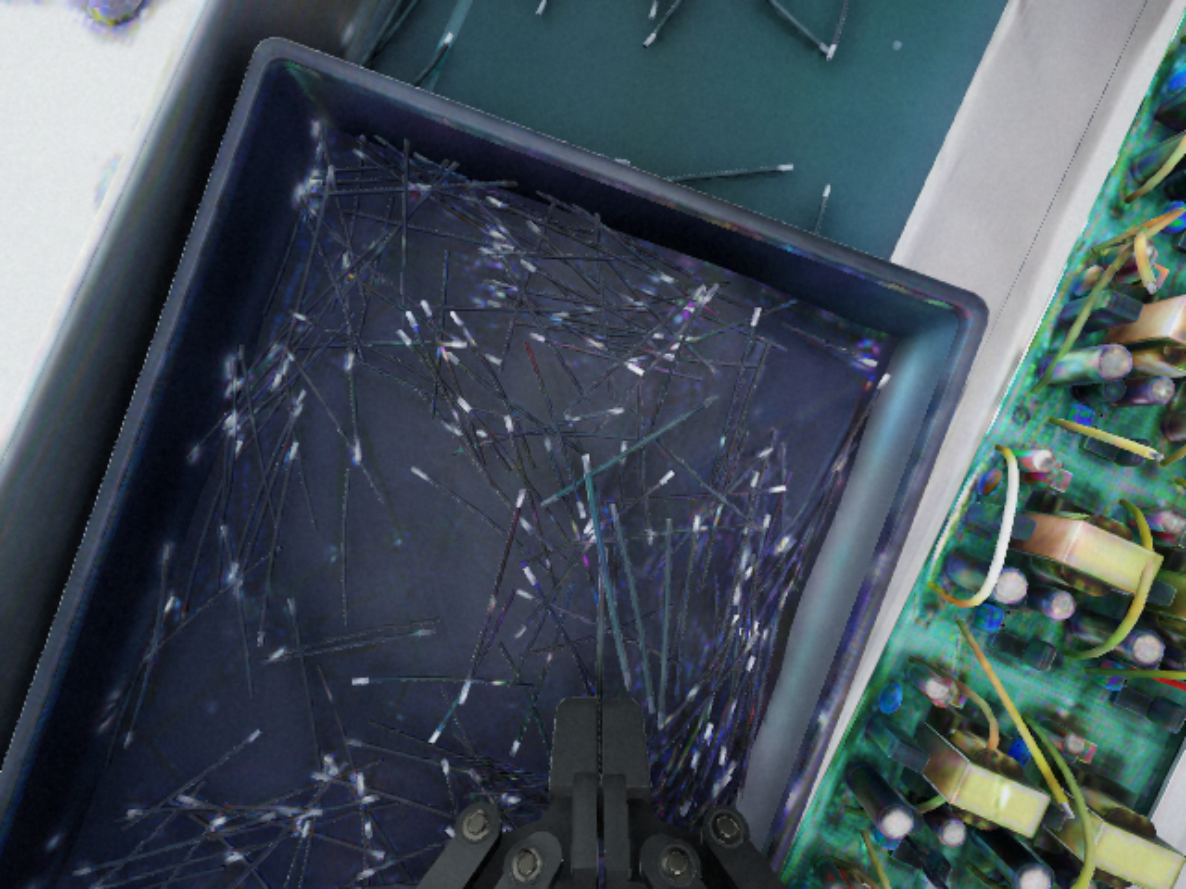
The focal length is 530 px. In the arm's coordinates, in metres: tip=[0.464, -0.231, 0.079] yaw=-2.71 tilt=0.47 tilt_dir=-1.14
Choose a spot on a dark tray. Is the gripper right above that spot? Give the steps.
Dark tray: pixel (243, 263)
Going straight down, the gripper lands at: (598, 654)
Error right in the image ≈ -0.084 m
Error up in the image ≈ 0.097 m
Image right, in the arm's axes = (cos(yaw), sin(yaw)) = (cos(-2.71), sin(-2.71)) = (-0.908, -0.418)
Image up, in the arm's axes = (-sin(yaw), cos(yaw)) = (0.418, -0.908)
Move = error right × image right + error up × image up = -0.084 × (-0.908, -0.418) + 0.097 × (0.418, -0.908) = (0.117, -0.053) m
Target = tip + move = (0.464, -0.231) + (0.117, -0.053) = (0.581, -0.284) m
Distance to move = √(0.117² + (-0.053)²) = 0.128 m
Lined up (within 0.02 m)? 0.128 ≥ 0.02, so no
